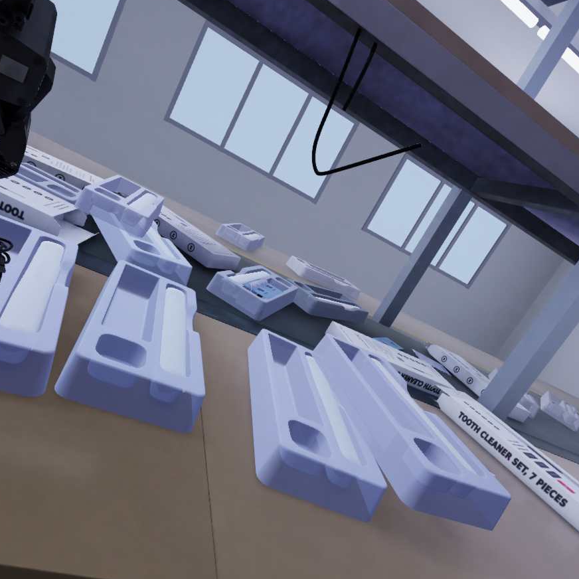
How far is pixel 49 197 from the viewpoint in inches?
23.22

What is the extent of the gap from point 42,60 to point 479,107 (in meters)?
0.538

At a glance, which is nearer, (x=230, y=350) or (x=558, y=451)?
(x=230, y=350)

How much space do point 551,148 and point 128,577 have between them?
2.386 ft

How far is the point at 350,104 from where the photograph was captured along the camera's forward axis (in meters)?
0.928

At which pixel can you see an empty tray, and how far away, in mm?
(391, 418), 361 mm

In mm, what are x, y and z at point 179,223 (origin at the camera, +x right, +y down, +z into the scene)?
(-220, -130, 859)

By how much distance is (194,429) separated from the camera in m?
0.319

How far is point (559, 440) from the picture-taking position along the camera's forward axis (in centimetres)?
98.3

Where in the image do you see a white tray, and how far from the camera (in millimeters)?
[216, 287], 665 millimeters

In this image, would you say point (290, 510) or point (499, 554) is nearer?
point (290, 510)

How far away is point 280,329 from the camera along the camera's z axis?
68.4cm

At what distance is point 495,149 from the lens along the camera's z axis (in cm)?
82.5

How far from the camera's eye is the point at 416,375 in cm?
74.8

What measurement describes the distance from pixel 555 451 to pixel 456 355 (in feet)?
1.084

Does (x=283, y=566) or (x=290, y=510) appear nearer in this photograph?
(x=283, y=566)

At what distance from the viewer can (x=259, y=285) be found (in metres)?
0.713

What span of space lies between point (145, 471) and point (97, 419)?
0.050 metres

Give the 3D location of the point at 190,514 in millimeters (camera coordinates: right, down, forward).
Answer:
(-58, 131, 244)
